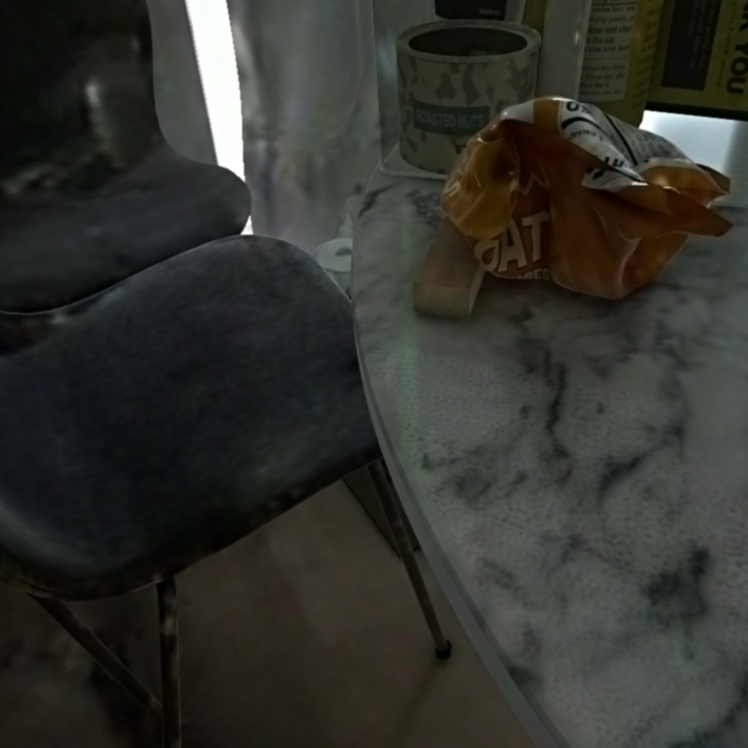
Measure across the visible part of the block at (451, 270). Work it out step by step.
Real size: about 2.9 cm
Edge pixels: (422, 260), (481, 281)
Apparent size = sqrt((481 - 422)^2 + (281 - 260)^2) = 63 px
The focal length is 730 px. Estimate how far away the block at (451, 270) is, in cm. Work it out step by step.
Distance = focal length * real size / apparent size = 730 * 2.9 / 63 = 33.6 cm
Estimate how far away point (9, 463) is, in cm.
63.9
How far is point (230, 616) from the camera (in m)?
1.048
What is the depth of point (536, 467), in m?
0.247
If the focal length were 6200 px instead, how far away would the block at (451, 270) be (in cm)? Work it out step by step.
Distance = focal length * real size / apparent size = 6200 * 2.9 / 63 = 285.4 cm
